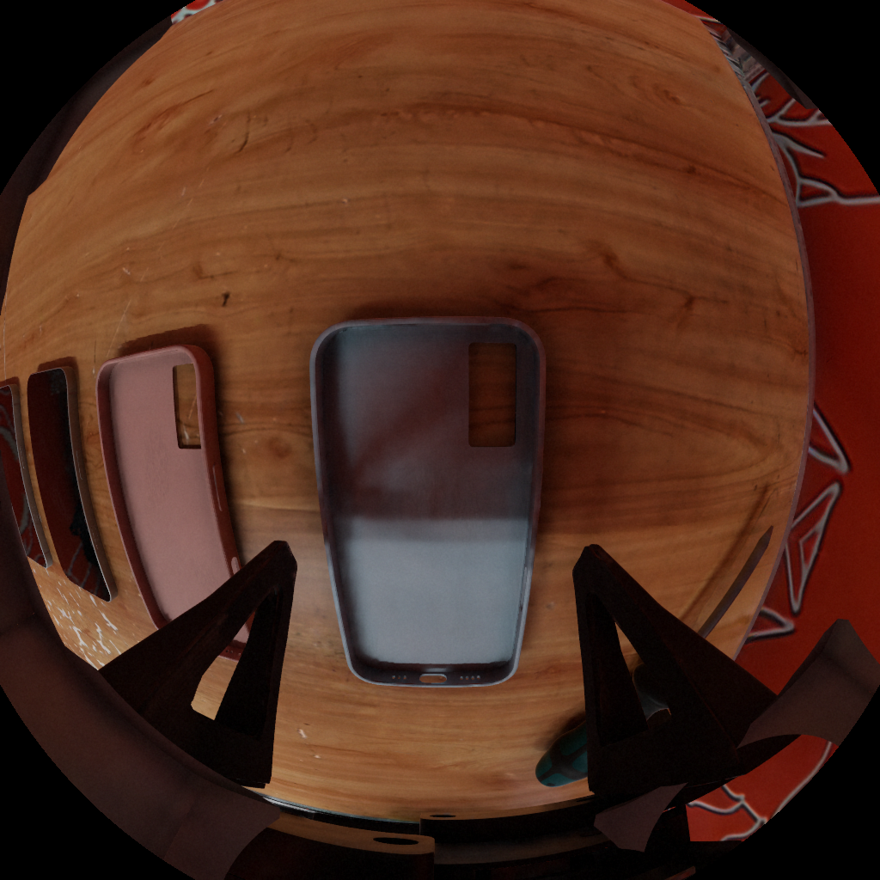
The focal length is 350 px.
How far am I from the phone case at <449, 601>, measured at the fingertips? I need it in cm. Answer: 4 cm
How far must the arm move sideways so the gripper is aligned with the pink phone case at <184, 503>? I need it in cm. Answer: 11 cm to the left
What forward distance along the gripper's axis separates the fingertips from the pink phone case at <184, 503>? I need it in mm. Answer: 23 mm
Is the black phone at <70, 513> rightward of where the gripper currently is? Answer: no
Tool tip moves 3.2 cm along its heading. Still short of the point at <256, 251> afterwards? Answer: yes
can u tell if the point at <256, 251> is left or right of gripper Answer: left
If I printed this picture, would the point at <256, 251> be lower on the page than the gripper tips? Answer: no
